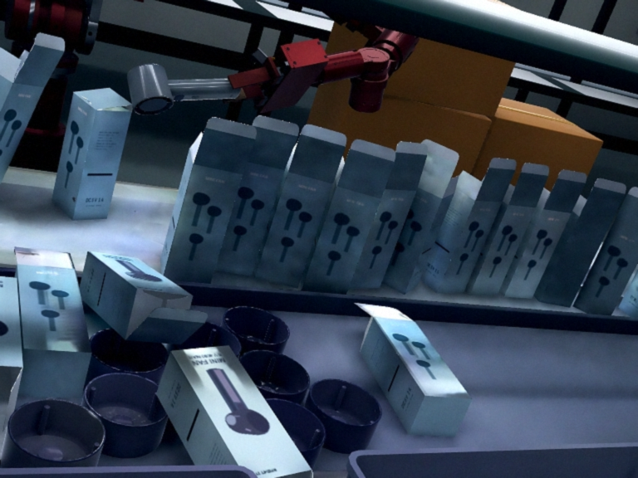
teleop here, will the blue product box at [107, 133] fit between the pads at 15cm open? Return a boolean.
true
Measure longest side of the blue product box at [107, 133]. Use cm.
approx. 20.4cm
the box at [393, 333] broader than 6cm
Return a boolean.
true
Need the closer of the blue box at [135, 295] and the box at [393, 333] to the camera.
the blue box
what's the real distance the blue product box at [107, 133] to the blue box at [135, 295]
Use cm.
approx. 38.9cm
